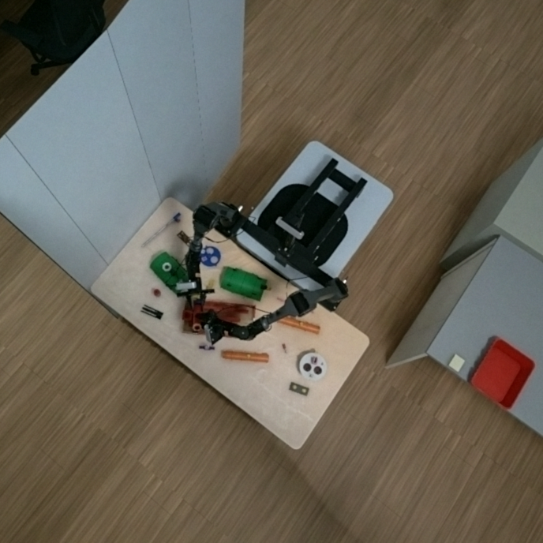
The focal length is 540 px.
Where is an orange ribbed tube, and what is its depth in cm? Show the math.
Position in the image: (254, 358)
Edge pixels: (222, 354), (268, 358)
Span in the image = sqrt((268 - 222)^2 + (358 - 354)^2) = 46 px
Physical span: about 20.7 cm
Depth = focal length * physical span / span in the image = 540 * 20.7 / 46 = 243.0 cm
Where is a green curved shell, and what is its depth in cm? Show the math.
Position in the image: (254, 282)
Edge pixels: (223, 276), (264, 290)
Span in the image = sqrt((264 - 223)^2 + (290 - 276)^2) = 43 px
Physical span: about 20.0 cm
Depth = focal length * physical span / span in the image = 540 * 20.0 / 43 = 251.2 cm
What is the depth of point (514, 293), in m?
2.587
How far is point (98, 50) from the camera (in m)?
1.537
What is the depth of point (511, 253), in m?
2.649
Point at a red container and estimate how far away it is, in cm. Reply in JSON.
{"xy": [499, 385], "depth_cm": 244.6}
